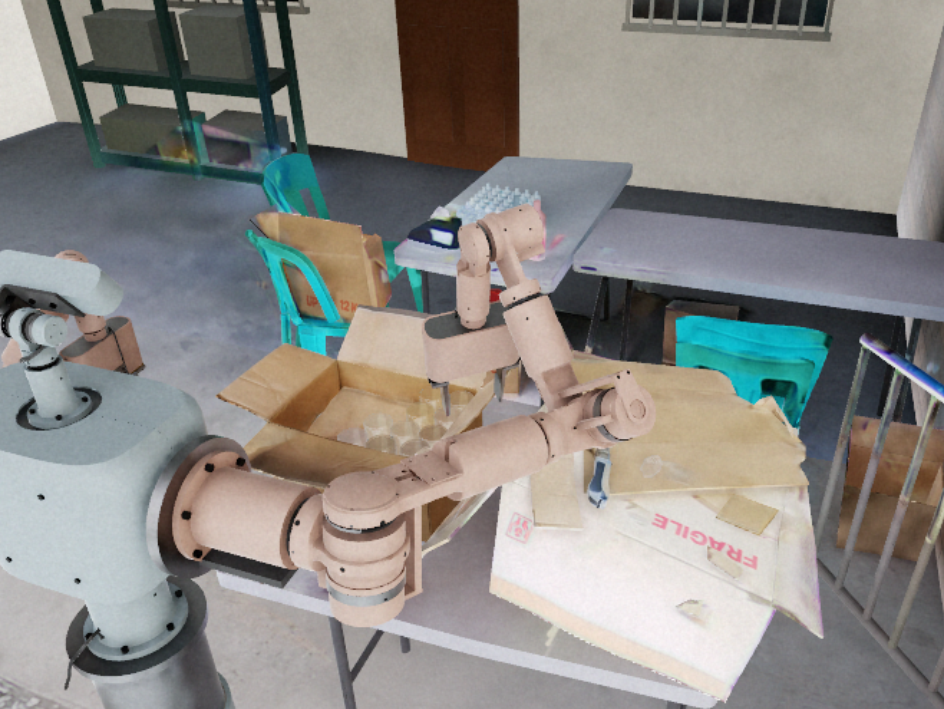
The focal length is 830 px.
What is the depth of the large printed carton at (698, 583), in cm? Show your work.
Actual size ≈ 52.2 cm
Opposite edges: (493, 551), (820, 602)
Size in pixels = √((820 - 493)² + (602 - 551)²) = 331 px
Depth = focal length · actual size / size in pixels = 830 · 52.2 / 331 = 130.9 cm
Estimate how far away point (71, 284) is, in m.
0.897
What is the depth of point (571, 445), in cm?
104.1
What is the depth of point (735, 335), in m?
2.188
